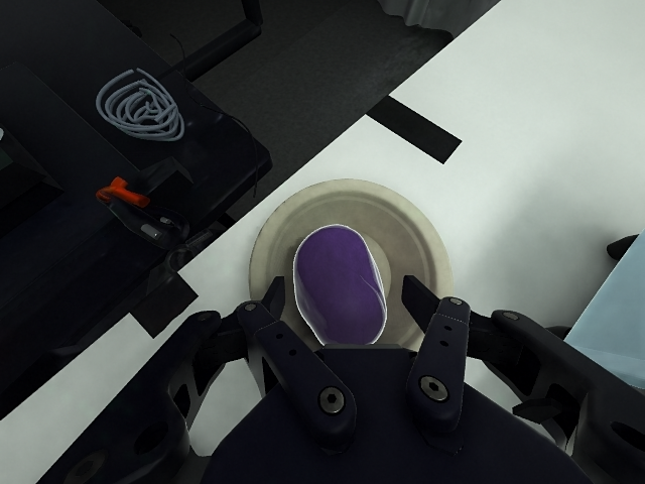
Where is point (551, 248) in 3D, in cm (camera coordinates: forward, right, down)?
(18.9, 23.0, 0.7)

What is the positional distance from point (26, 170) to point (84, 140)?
3.39 inches

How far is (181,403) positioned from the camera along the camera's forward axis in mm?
65

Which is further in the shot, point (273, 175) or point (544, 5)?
point (273, 175)

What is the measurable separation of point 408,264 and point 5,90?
60.8 centimetres

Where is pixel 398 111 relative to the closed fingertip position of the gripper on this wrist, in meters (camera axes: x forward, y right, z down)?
(0.088, 0.080, -0.193)

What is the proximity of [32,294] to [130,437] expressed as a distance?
12.94 inches

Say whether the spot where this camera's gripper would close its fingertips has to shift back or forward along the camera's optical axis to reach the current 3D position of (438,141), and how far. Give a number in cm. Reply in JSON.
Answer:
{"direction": "forward", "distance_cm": 7.6}

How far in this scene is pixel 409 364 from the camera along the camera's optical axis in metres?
0.063

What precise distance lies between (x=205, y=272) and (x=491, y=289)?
0.270 metres

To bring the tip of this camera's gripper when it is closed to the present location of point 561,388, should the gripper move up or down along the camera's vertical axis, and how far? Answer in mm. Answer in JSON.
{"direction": "down", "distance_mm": 19}

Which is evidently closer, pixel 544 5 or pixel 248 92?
pixel 544 5

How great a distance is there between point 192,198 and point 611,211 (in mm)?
480

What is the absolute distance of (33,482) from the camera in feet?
0.444

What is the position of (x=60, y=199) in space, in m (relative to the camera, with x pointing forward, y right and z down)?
(0.231, -0.320, -0.052)

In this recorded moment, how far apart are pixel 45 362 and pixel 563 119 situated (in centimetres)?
63.3

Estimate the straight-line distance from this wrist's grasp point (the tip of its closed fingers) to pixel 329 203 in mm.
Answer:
69

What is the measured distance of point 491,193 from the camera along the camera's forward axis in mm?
205

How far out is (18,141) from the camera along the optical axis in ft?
0.832

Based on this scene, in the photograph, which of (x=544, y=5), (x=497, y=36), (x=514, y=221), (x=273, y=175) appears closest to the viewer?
(x=514, y=221)

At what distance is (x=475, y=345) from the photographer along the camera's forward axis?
0.085 m

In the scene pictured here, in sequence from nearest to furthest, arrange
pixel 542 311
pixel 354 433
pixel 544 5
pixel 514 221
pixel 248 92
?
pixel 354 433, pixel 542 311, pixel 514 221, pixel 544 5, pixel 248 92

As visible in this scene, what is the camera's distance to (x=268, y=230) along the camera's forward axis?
0.494 ft

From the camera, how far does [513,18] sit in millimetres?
291

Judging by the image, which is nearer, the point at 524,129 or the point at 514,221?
the point at 514,221

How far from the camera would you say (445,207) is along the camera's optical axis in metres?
0.200

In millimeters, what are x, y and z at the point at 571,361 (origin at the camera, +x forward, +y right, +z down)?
(60, 80, 38)
